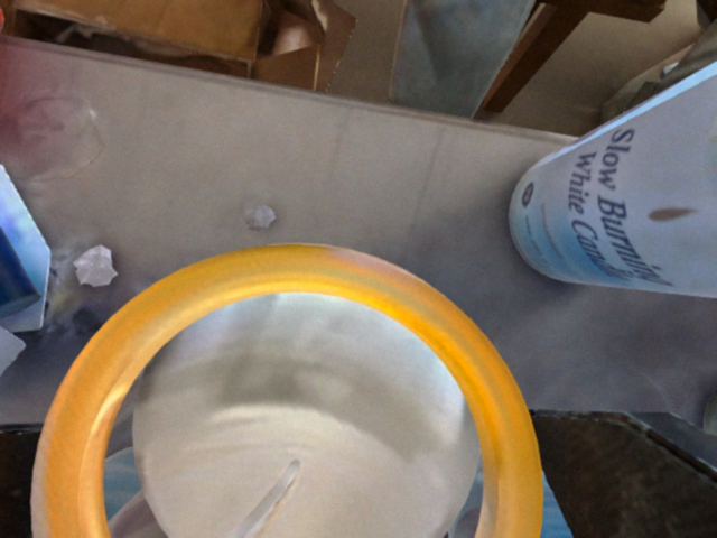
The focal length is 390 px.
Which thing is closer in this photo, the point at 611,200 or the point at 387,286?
the point at 387,286

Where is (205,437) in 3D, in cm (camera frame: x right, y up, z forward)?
(-3.0, -3.3, 7.6)

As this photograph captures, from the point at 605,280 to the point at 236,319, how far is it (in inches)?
5.43

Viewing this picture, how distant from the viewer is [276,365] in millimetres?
77

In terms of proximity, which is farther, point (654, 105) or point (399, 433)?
point (654, 105)

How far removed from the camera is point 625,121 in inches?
4.70

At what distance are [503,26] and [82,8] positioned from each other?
2.204 feet

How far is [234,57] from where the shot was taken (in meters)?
0.59

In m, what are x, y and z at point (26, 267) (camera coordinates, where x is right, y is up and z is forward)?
(-0.167, 0.001, 0.195)

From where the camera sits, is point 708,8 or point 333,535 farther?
point 708,8

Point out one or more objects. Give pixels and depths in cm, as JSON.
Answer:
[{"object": "scrap", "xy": [90, 272], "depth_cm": 19.1}]

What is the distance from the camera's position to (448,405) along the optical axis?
7.6cm

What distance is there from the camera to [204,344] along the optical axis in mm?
76

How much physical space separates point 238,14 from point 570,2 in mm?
495

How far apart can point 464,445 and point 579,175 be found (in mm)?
104

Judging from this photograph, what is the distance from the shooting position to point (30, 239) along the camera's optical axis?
195 millimetres

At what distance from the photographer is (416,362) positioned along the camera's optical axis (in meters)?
0.08

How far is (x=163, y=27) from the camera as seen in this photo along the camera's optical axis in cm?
60.5
